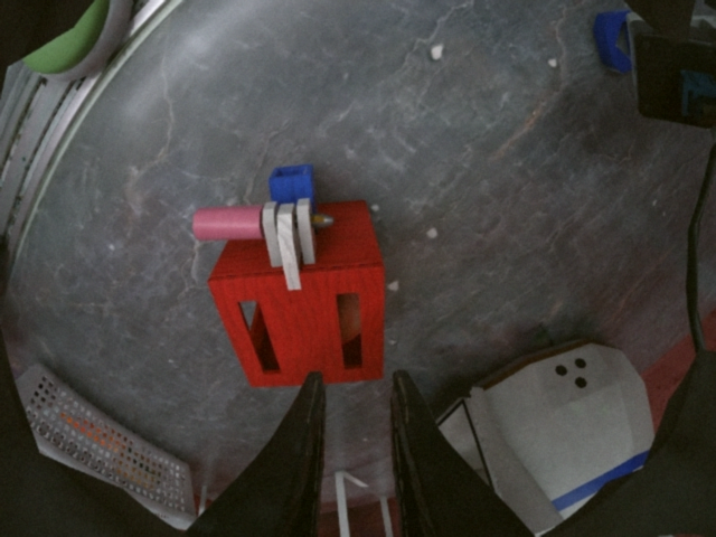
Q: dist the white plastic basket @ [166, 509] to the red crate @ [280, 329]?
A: around 14.4 inches
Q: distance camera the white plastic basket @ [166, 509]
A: around 10.8 inches
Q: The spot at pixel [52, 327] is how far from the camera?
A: around 9.0 inches
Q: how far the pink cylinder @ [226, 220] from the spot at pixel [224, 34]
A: around 4.2 inches
